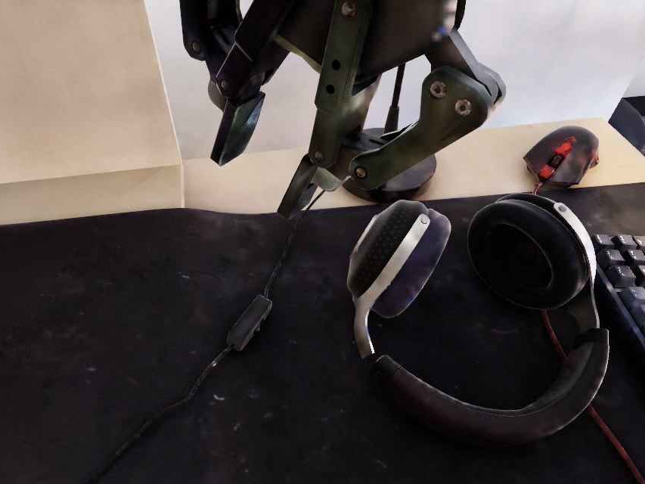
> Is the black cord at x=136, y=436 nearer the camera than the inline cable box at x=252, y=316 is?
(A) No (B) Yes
B
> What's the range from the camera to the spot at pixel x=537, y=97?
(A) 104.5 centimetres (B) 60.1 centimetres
A
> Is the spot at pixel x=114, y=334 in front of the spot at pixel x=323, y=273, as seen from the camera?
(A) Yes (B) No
A
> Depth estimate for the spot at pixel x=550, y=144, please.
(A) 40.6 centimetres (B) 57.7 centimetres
B
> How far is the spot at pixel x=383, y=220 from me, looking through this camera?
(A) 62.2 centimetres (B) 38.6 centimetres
B
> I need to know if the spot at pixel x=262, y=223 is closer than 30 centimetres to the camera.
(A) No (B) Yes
A
